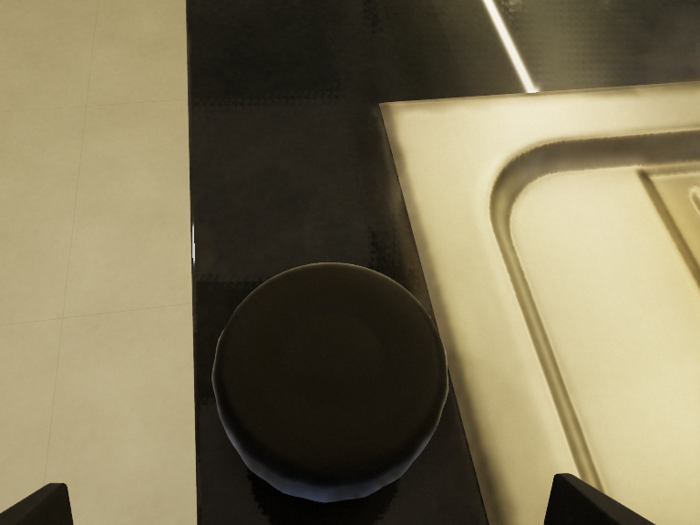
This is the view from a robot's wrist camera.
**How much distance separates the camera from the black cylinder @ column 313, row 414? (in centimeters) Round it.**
12 cm

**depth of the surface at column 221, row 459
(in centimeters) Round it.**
16 cm

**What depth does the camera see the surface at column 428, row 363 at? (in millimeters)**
124 mm

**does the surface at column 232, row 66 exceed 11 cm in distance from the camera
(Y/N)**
Y

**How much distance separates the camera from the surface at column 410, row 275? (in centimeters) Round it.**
20 cm

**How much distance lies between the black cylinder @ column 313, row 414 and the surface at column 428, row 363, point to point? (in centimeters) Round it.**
3 cm

